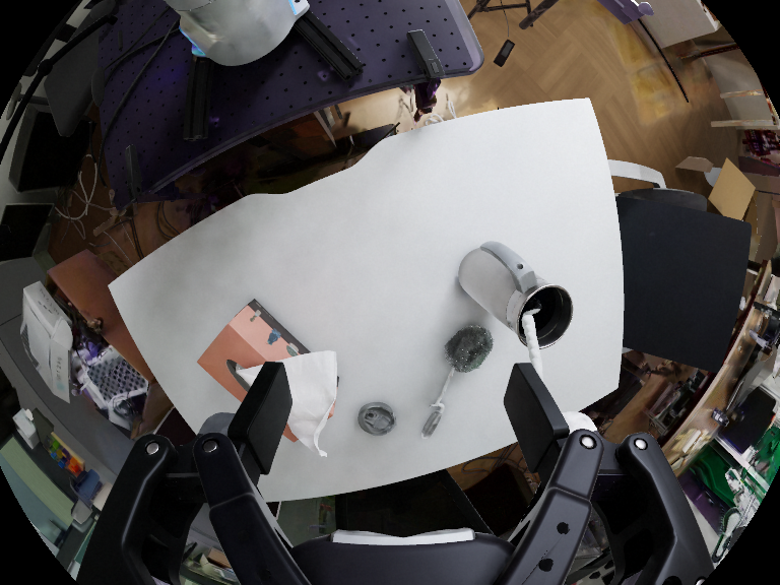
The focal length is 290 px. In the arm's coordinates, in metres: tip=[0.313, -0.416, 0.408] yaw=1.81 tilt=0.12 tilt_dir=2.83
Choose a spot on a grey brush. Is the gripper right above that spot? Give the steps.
Grey brush: pixel (477, 347)
Spot straight below the gripper: (377, 238)
Offset right in the image ≈ 0.184 m
Offset up in the image ≈ -0.197 m
Image right, in the arm's axes = (cos(yaw), sin(yaw)) = (cos(1.81), sin(1.81)) = (-0.237, 0.972)
Image up, in the arm's axes = (-sin(yaw), cos(yaw)) = (-0.972, -0.237)
Move = offset right × image right + offset up × image up = 0.184 × (-0.237, 0.972) + (-0.197) × (-0.972, -0.237) = (0.148, 0.226) m
New position = tip + move = (0.313, -0.416) + (0.148, 0.226) = (0.461, -0.190) m
Length of the move = √(0.148² + 0.226²) = 0.270 m
Lined up (within 0.02 m)? 0.270 ≥ 0.02, so no
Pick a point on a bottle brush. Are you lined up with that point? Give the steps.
Bottle brush: pixel (531, 302)
Spot straight below the gripper: (377, 238)
Offset right in the image ≈ 0.190 m
Offset up in the image ≈ -0.053 m
Image right, in the arm's axes = (cos(yaw), sin(yaw)) = (cos(1.81), sin(1.81)) = (-0.237, 0.972)
Image up, in the arm's axes = (-sin(yaw), cos(yaw)) = (-0.972, -0.237)
Move = offset right × image right + offset up × image up = 0.190 × (-0.237, 0.972) + (-0.053) × (-0.972, -0.237) = (0.006, 0.197) m
New position = tip + move = (0.313, -0.416) + (0.006, 0.197) = (0.319, -0.219) m
Length of the move = √(0.006² + 0.197²) = 0.197 m
Lined up (within 0.02 m)? 0.197 ≥ 0.02, so no
